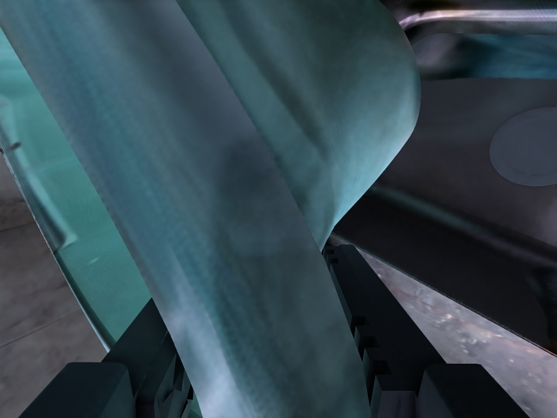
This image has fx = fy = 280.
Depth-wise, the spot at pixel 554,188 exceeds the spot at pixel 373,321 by 10 in.
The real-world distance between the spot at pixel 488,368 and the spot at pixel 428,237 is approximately 6 in.
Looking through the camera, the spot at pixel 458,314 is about 11 in away.
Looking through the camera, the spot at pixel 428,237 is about 15 in away.
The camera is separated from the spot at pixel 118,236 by 10 in.
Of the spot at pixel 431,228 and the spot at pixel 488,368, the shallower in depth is the spot at pixel 488,368.
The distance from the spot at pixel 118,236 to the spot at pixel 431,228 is 15 in.
